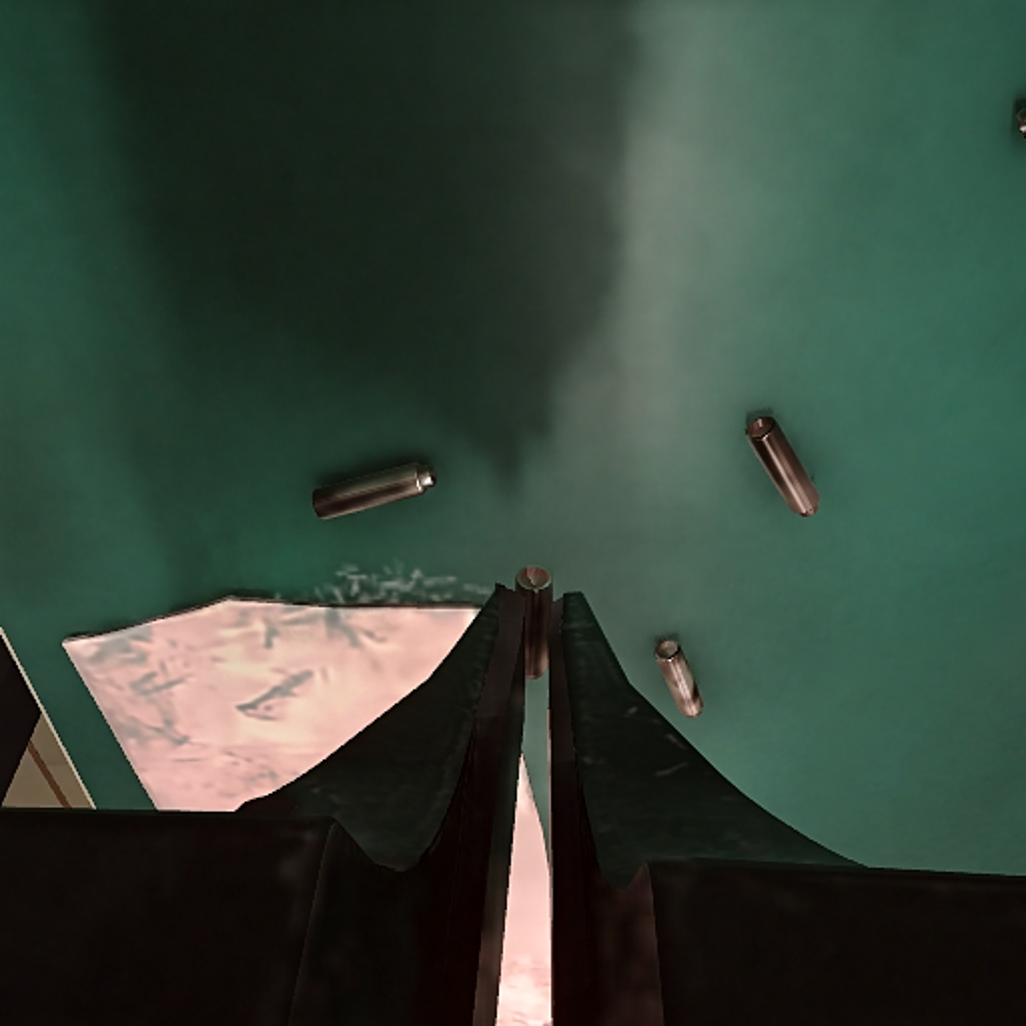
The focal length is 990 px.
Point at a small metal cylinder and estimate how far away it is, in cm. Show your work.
Position in the image: (393, 483)
Edges: (312, 506), (434, 474)
Size in the image = √((434 - 312)² + (506 - 474)²) = 126 px
Actual size ≈ 2.1 cm
Distance = focal length × actual size / size in the image = 990 × 2.1 / 126 = 16.5 cm
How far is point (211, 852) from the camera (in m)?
0.034
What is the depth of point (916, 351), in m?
0.154
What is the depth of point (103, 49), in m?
0.124
